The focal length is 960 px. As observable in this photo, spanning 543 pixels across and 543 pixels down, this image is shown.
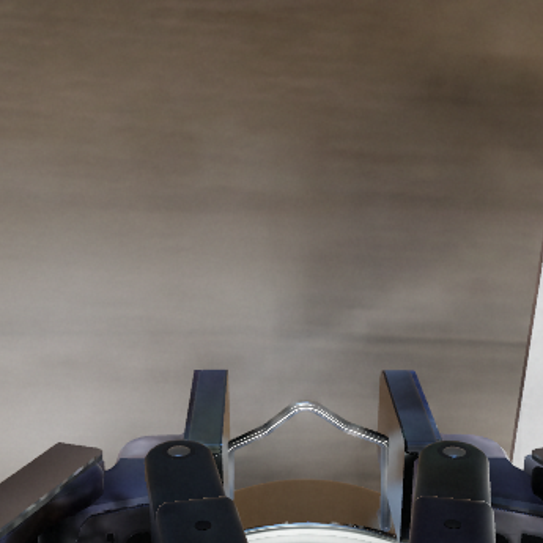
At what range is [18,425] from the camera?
0.813ft

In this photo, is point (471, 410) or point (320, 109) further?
point (471, 410)

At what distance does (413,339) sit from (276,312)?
3.5 cm

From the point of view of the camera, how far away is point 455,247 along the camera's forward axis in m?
0.234

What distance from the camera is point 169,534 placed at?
0.438 feet

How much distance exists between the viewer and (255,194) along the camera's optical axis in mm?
230

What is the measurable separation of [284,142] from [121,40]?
43 millimetres

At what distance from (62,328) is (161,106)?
0.061m

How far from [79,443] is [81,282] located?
44 mm

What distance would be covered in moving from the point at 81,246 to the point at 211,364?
0.044m

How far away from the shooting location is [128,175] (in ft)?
0.750

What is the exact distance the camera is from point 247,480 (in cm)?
25.3

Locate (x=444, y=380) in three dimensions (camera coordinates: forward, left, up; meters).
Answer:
(0.244, -0.044, -0.028)

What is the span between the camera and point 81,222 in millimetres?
232

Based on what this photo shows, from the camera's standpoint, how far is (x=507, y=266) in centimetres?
23.6

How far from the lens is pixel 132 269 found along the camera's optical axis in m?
0.236

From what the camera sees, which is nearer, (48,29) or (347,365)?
(48,29)

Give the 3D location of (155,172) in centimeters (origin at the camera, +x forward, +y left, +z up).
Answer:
(22.8, 2.8, 2.3)

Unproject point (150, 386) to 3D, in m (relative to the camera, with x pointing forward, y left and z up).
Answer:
(0.245, 0.031, -0.030)

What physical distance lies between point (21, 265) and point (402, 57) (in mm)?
104
